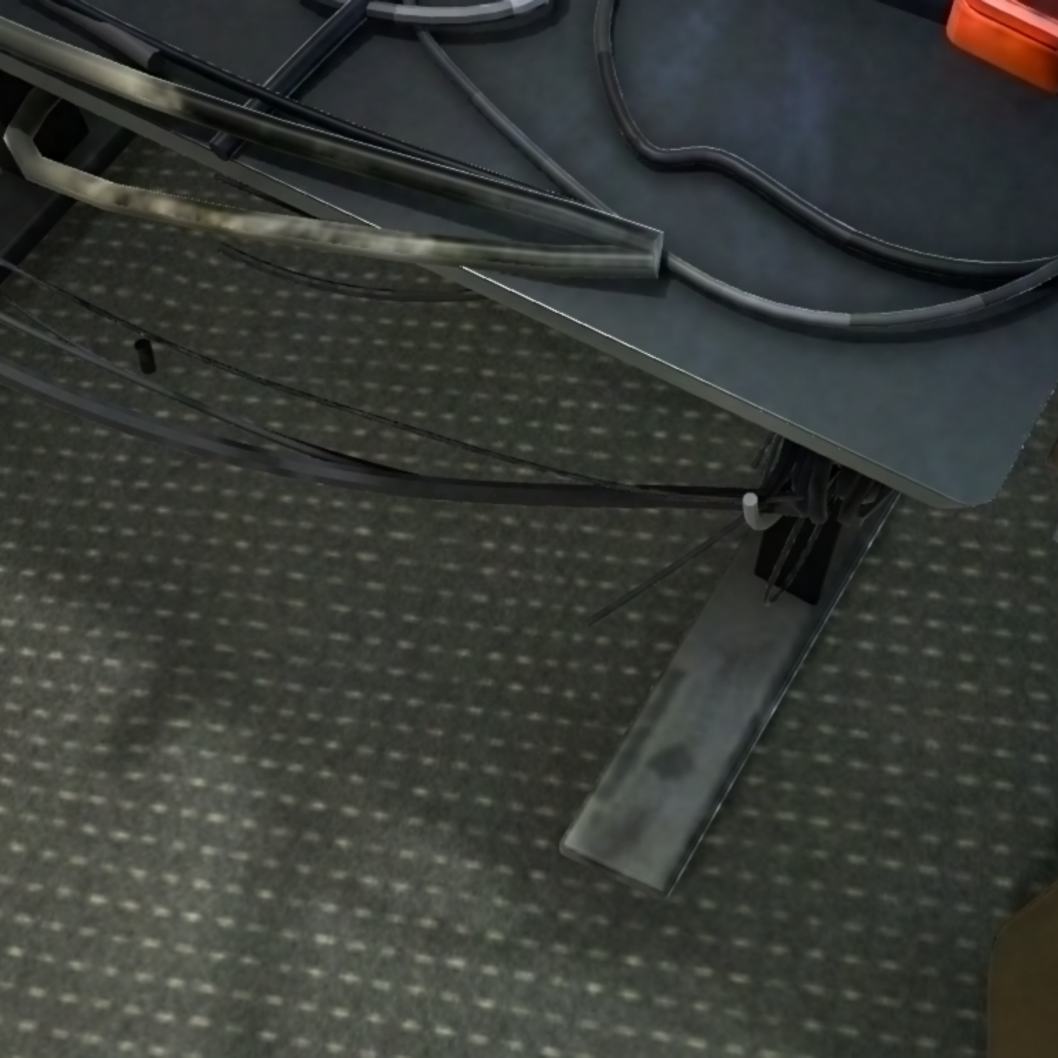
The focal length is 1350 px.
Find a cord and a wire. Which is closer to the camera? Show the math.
Cord: pixel (436, 15), depth: about 44.4 cm
Wire: pixel (190, 354), depth: about 61.6 cm
Comparison: 44.4 < 61.6
Closer to the camera: cord
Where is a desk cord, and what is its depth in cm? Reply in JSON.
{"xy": [613, 88], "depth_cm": 42.8}
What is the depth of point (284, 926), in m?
1.05
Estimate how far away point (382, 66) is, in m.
0.45
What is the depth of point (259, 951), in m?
1.04
